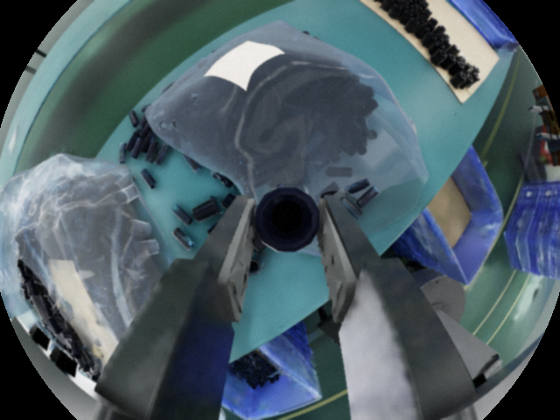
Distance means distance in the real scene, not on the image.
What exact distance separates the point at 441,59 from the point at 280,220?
0.42 metres

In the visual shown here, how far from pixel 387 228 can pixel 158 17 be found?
0.64 m

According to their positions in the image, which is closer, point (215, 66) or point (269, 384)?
point (215, 66)

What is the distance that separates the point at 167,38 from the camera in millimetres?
250

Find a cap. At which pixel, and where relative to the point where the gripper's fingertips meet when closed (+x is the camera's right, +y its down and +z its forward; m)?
(297, 220), offset (0.005, 0.002, 0.015)

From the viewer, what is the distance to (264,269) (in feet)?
0.80

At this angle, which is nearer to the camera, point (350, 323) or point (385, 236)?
point (350, 323)

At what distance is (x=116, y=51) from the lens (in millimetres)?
254

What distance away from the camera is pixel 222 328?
35 millimetres

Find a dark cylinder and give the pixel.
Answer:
(362, 203)

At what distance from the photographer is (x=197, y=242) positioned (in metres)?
0.24

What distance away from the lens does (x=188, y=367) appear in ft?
0.06

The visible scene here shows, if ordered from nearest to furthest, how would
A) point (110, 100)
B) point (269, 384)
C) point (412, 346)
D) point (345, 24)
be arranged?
1. point (412, 346)
2. point (345, 24)
3. point (110, 100)
4. point (269, 384)

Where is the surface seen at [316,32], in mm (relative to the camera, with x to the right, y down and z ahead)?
(60, -291, 236)

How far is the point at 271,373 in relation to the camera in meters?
0.69

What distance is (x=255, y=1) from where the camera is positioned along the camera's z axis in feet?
0.80

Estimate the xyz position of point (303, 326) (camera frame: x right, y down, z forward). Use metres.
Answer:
(0.127, 0.641, 0.971)

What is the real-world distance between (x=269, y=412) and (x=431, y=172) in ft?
3.05

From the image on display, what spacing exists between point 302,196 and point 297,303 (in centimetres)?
22.6

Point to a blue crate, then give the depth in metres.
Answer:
(443, 260), 0.523 metres
